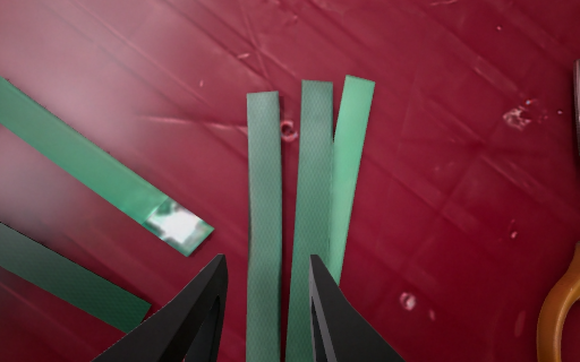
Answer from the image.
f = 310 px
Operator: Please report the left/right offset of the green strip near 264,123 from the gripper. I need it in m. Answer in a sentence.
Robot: The left/right gap between the gripper fingers and the green strip near 264,123 measures 0.004 m left.
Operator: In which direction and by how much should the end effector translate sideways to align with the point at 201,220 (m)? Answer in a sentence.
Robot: For the fingers to line up with the point at 201,220, the hand should shift 0.033 m left.
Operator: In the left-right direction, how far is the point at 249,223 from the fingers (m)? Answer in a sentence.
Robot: For the fingers to line up with the point at 249,223, the hand should shift 0.011 m left.
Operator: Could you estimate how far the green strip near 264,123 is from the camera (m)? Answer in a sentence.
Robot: The z-distance from the camera to the green strip near 264,123 is 0.151 m.
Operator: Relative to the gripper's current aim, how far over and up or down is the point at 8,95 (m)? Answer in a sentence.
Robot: For the TCP to aim directly at the point at 8,95, the required in-plane correction is 0.119 m left and 0.051 m up.
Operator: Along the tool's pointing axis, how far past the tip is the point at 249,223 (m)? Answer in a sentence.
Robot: Only counting the approach direction, the point at 249,223 is forward of the fingertip plane by 0.030 m.
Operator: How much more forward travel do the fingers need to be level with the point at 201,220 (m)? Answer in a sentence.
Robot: Along the gripper's pointing direction, the point at 201,220 lies ahead of the fingertips by 0.029 m.
